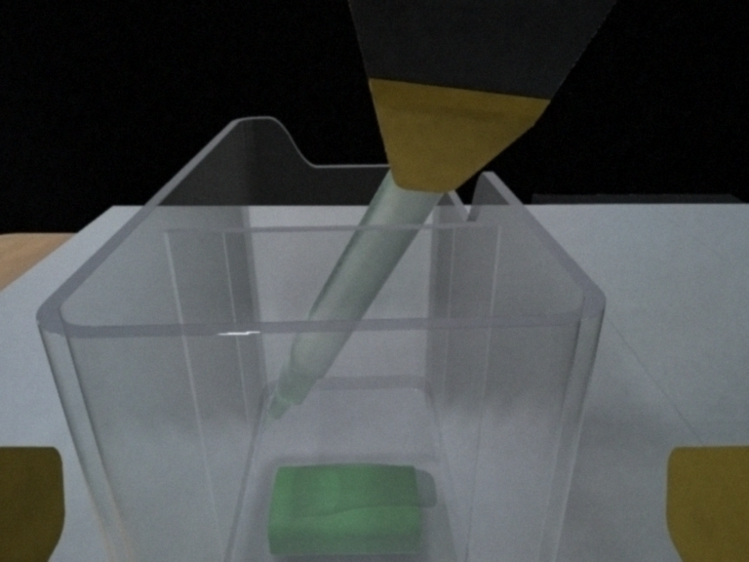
Question: How far to the left or right of where the gripper is pointing is the spot at <393, 157>?
Answer: I'd say 0.2 inches to the right.

Question: If the end effector travels 3 inches straight along where it's pointed, does it stop short of the spot at <642, 333>?
Answer: yes

Question: To center the gripper's aim on the spot at <393, 157>, which vertical direction in the camera picture?
Answer: Up from the camera's view.

Question: fingertips—the spot at <696, 396> distance?
Answer: Close to 6.7 inches.

Question: Along the gripper's pointing direction, would the spot at <393, 157> lie beyond a 0.7 inches advance?
Answer: yes

